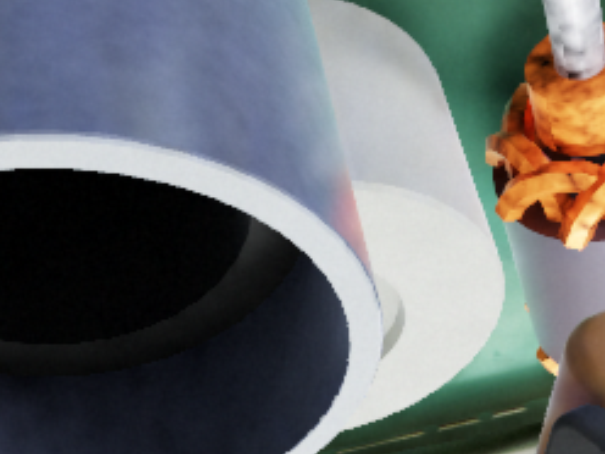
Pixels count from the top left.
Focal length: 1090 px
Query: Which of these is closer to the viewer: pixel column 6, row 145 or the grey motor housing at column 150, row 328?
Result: pixel column 6, row 145
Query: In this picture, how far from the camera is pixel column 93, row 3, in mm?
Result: 104
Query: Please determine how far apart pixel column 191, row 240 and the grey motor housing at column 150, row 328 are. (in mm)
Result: 14
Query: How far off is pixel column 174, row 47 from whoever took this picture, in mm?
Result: 104
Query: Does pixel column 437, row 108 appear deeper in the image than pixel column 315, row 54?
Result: yes
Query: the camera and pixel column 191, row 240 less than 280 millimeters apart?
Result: yes
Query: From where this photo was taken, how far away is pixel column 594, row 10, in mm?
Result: 213
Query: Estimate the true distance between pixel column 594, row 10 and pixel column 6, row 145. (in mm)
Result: 149
